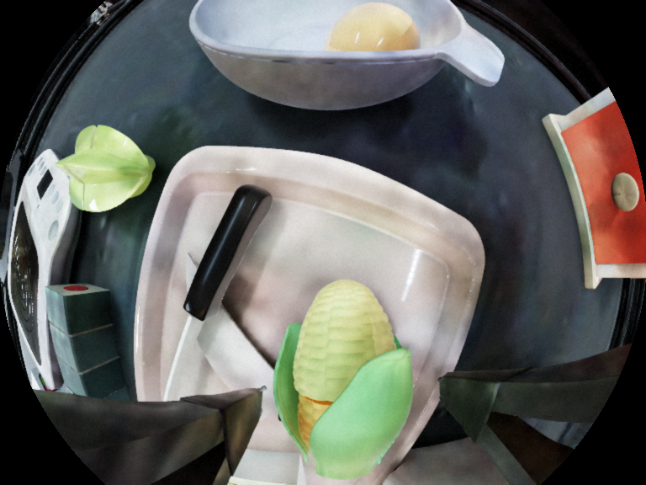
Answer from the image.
Please tell me the depth of the dark green segmented block near (88, 341) as seen from the camera. (Unit: cm) Return JSON.
Answer: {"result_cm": 6.6}
Could you estimate how far the black handled utensil near (244, 209) is from the camera (cm)? Return JSON.
Answer: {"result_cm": 7.3}
Roughly how far is the spot at (503, 106) from the black handled utensil near (244, 209) in the actual scene (cm)? Return JSON.
Answer: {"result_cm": 17.9}
Please determine how far apart the green ribbed toy near (78, 184) and the dark green segmented block near (88, 341) are. (Unit: cm) Return JSON.
Answer: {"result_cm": 8.7}
